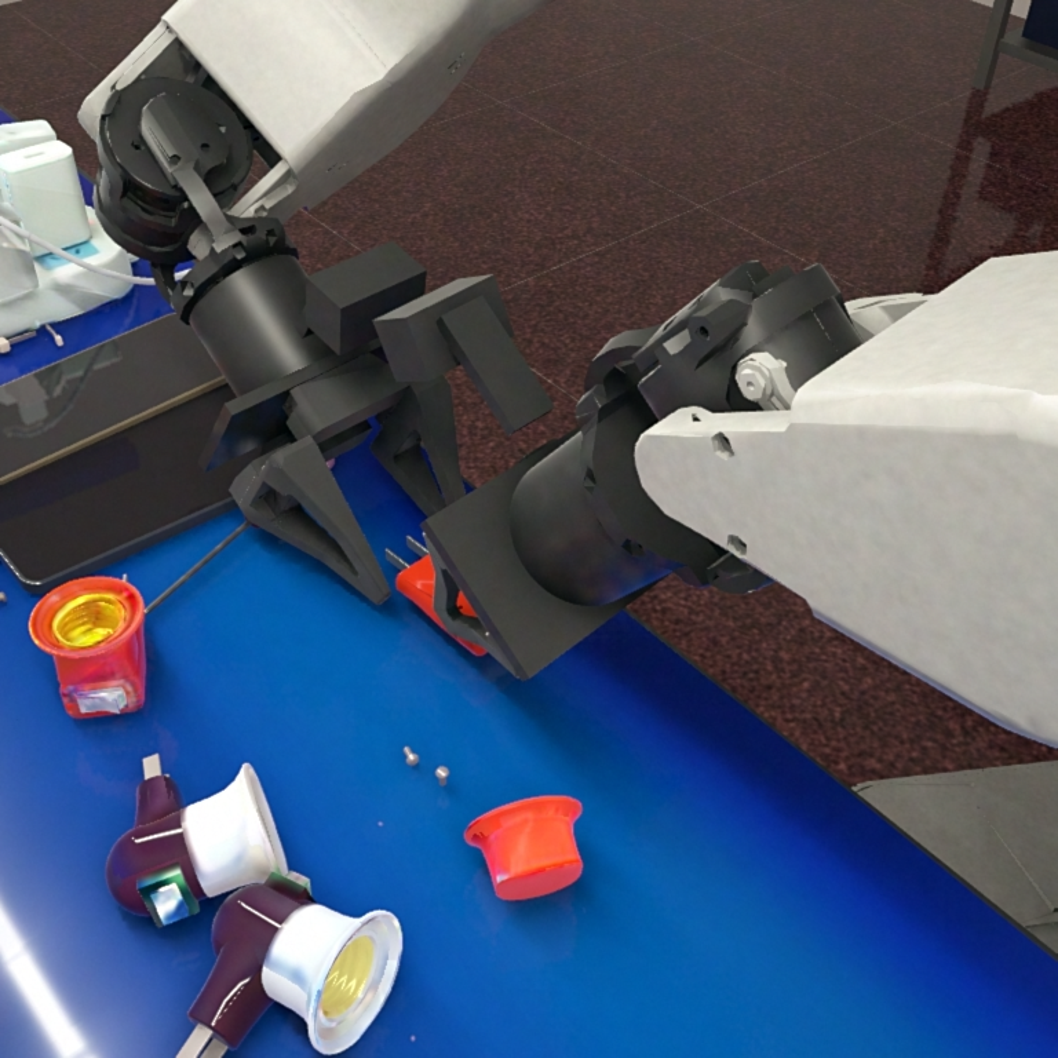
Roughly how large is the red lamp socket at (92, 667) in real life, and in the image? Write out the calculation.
Actual size ≈ 5.7 cm
Edge pixels: (81, 578), (99, 716)
Size in pixels = √((99 − 81)² + (716 − 578)²) = 139 px
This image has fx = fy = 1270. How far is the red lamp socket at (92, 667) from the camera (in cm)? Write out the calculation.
Distance = focal length × actual size ÷ size in pixels = 1270 × 5.7 ÷ 139 = 52.1 cm
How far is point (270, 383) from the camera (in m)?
0.536
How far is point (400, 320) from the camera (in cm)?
44.4
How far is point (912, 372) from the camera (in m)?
0.274
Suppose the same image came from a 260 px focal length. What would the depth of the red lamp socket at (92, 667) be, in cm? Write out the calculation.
Distance = focal length × actual size ÷ size in pixels = 260 × 5.7 ÷ 139 = 10.7 cm
